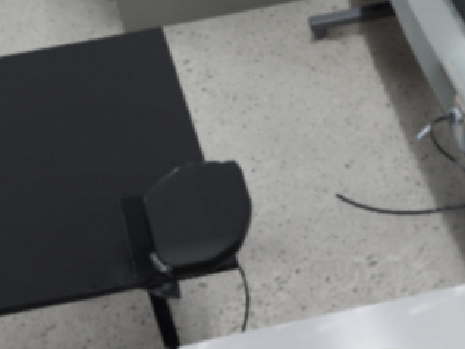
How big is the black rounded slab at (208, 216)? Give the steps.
True span ~ 16.3 cm
Edges: (149, 223), (252, 212)
Apparent span = sqrt((252 - 149)**2 + (223 - 212)**2) = 104 px
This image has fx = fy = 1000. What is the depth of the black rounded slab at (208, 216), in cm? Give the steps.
Distance from the camera = focal length * true span / apparent span = 1000 * 16.3 / 104 = 156.7 cm
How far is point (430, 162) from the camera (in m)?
2.571
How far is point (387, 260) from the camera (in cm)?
238.0
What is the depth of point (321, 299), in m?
2.322
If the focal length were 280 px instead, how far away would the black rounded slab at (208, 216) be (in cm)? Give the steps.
Distance from the camera = focal length * true span / apparent span = 280 * 16.3 / 104 = 43.9 cm
